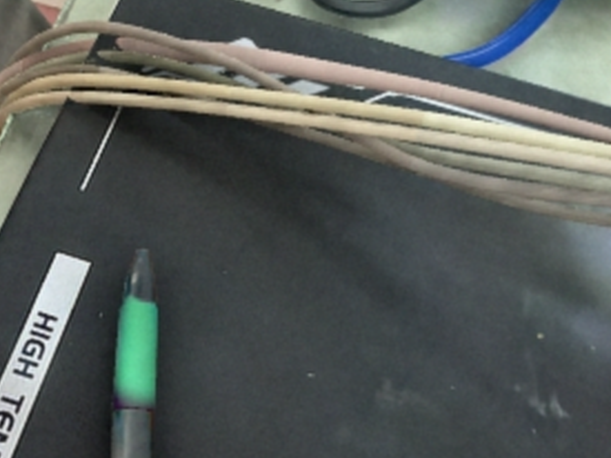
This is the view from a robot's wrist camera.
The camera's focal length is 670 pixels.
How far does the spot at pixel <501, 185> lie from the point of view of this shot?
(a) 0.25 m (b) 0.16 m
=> (b) 0.16 m
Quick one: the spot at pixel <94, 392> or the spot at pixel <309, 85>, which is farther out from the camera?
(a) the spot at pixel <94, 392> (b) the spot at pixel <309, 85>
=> (b) the spot at pixel <309, 85>
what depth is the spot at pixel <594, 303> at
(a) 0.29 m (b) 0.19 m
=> (b) 0.19 m
